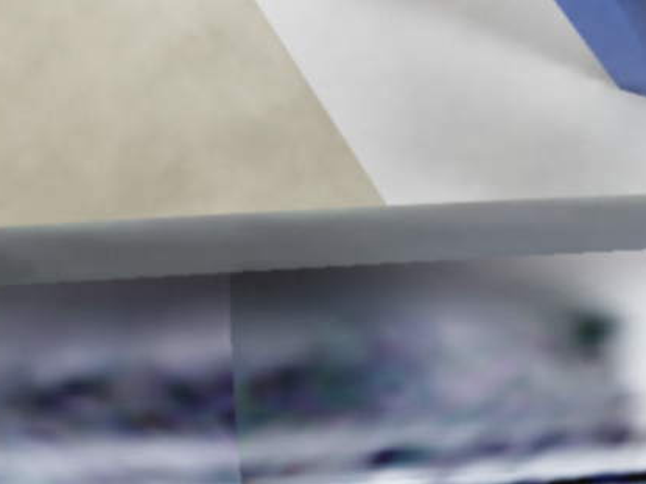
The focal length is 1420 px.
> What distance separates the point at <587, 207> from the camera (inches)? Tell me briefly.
About 5.0 inches from the camera.
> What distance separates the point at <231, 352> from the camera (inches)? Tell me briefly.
About 4.4 inches from the camera.
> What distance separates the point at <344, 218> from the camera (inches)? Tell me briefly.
About 5.0 inches from the camera.
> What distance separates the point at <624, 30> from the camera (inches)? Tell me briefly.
About 22.8 inches from the camera.
